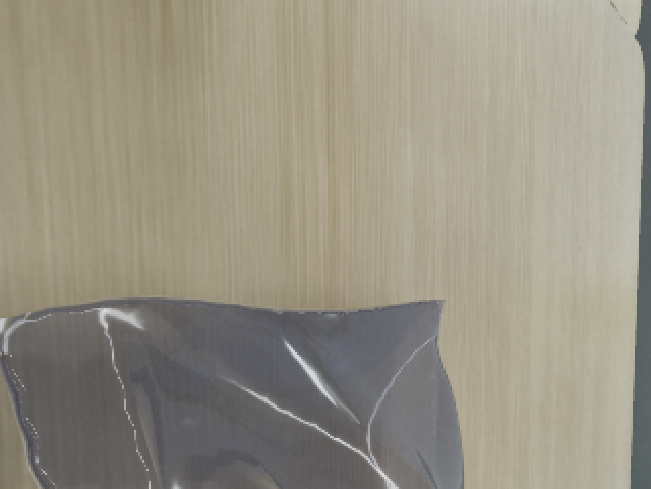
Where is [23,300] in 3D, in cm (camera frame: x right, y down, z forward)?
(-7.2, 1.4, 15.3)

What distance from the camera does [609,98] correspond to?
22.38 inches

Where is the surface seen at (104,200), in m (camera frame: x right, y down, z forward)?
(-0.058, -0.011, 0.168)

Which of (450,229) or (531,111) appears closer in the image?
(450,229)

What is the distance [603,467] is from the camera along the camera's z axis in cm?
59.6

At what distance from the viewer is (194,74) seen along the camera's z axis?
189 mm

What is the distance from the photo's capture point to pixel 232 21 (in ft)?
0.657

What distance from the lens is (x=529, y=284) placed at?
40.7 centimetres

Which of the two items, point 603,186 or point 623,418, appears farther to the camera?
point 623,418

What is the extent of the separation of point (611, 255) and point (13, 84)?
23.55 inches

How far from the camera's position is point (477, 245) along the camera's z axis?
33.8 cm

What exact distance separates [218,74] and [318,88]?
0.048 metres

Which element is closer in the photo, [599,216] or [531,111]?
[531,111]

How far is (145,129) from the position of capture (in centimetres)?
17.7

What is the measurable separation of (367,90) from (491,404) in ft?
0.732

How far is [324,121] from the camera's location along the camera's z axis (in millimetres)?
234

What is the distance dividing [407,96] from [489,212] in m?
0.109

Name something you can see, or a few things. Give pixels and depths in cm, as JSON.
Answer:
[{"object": "clear plastic packaging", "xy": [259, 461], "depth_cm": 14.2}]
